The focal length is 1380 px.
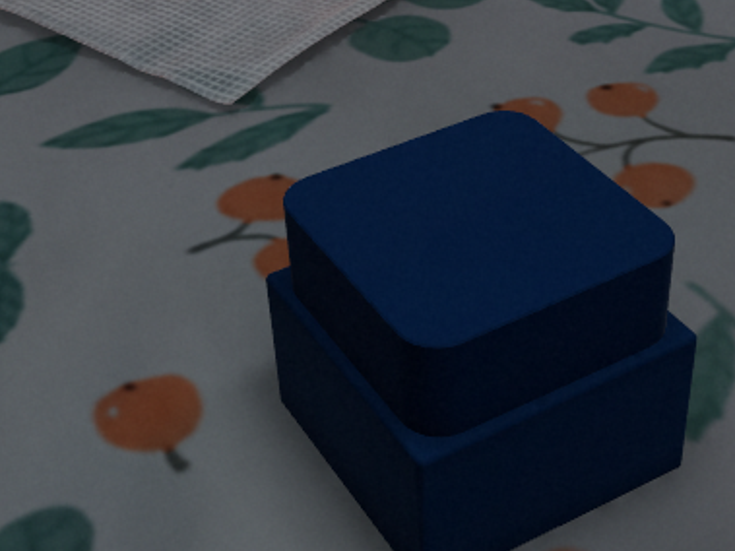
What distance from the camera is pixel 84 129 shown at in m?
0.402

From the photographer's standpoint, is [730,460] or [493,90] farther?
[493,90]

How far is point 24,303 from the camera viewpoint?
340mm

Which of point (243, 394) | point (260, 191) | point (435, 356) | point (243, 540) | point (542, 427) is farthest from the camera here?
point (260, 191)

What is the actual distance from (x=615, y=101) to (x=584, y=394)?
163 mm

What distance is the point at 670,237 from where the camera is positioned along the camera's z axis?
0.253 m

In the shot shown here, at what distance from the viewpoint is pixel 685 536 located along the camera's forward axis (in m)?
0.273

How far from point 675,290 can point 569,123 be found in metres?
0.077

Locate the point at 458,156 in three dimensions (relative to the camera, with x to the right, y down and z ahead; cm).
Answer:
(1.8, -2.4, 27.7)

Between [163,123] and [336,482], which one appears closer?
[336,482]

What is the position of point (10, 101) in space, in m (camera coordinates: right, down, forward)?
(-0.107, -0.052, 0.416)

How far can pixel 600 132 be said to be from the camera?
386 mm

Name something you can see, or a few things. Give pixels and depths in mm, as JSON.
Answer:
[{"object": "blue block", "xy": [518, 280], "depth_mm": 246}]

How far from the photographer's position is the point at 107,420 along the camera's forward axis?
1.004 ft

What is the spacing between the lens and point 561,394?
0.832ft

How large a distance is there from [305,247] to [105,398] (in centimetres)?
7.5

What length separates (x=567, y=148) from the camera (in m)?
0.277

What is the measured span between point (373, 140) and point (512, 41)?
2.70 inches
